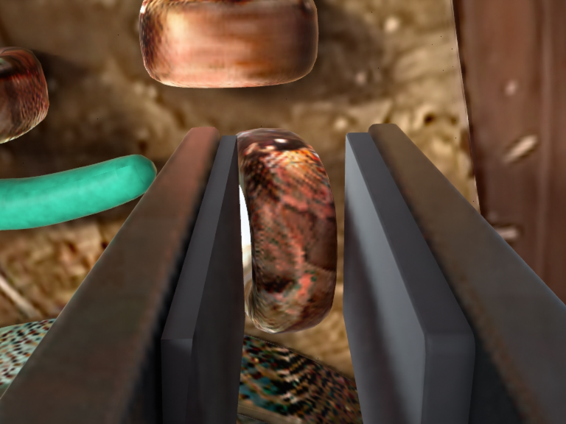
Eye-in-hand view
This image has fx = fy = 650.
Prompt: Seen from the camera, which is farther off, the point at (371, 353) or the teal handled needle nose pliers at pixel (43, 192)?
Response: The teal handled needle nose pliers at pixel (43, 192)

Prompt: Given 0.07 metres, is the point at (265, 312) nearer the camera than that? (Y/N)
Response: N

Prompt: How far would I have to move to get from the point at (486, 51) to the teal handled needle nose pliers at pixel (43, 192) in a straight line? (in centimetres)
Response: 8.5 centimetres

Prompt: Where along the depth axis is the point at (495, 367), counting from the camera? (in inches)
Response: 1.5 inches

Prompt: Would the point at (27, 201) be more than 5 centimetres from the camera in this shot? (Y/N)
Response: Y

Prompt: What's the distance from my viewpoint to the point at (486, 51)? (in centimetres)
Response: 12.3 centimetres

